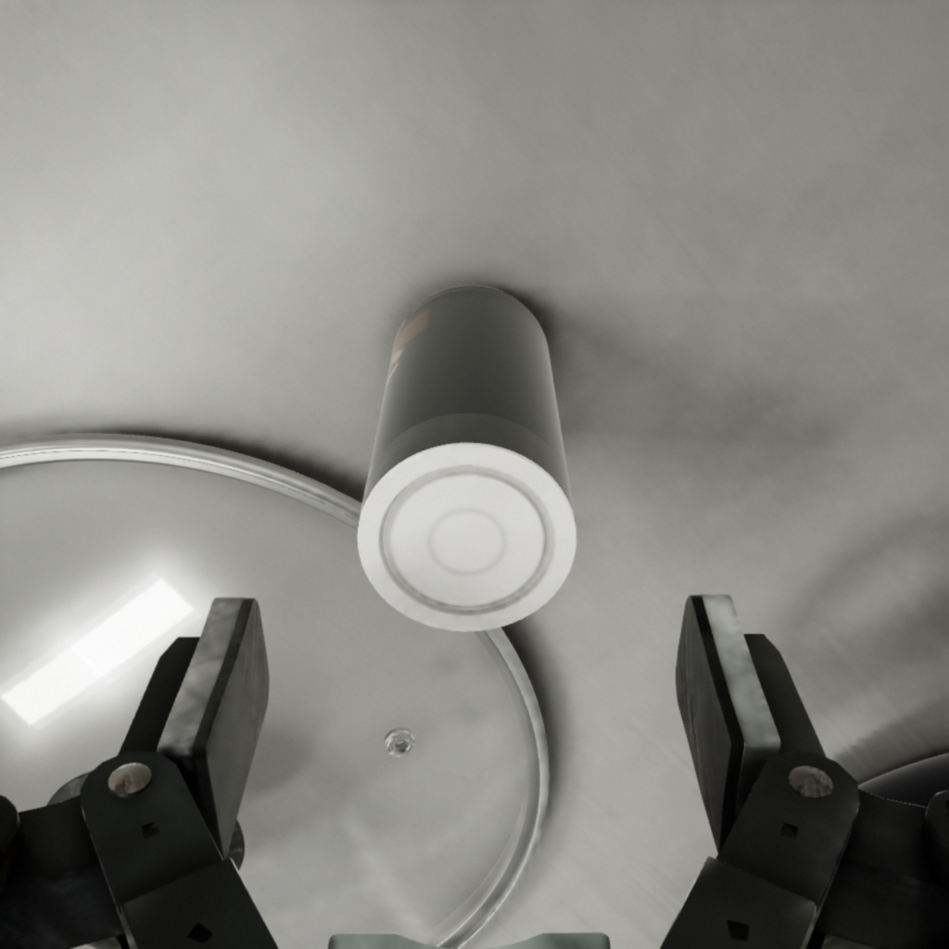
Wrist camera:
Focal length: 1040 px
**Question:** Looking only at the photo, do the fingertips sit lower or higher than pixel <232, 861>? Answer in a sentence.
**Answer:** The fingertips are higher in the photo.

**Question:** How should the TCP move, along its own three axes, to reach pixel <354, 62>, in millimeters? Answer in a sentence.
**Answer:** The hand-frame displacement from the fingertips to pixel <354, 62> is 27 millimeters to the left, 75 millimeters up and 106 millimeters forward.

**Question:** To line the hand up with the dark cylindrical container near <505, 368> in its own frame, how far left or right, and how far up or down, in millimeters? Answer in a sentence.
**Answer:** The alignment correction needed for the dark cylindrical container near <505, 368> in the gripper frame is 7 millimeters to the right and 23 millimeters up.

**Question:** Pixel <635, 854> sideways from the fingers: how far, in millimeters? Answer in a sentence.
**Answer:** Measured left/right from the fingertips, pixel <635, 854> sits 56 millimeters to the right.

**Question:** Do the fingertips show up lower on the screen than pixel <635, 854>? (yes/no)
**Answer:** No.

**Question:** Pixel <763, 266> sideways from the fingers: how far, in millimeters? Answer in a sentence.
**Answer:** Measured left/right from the fingertips, pixel <763, 266> sits 73 millimeters to the right.

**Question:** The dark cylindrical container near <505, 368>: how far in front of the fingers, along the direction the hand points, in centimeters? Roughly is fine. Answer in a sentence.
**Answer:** The approach depth from the fingertips to the dark cylindrical container near <505, 368> is about 5 centimeters.

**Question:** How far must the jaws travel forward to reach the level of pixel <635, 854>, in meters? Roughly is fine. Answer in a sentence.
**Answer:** The axial distance from the jaws to pixel <635, 854> is 0.11 meters.

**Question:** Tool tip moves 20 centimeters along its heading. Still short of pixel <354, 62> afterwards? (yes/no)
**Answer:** no

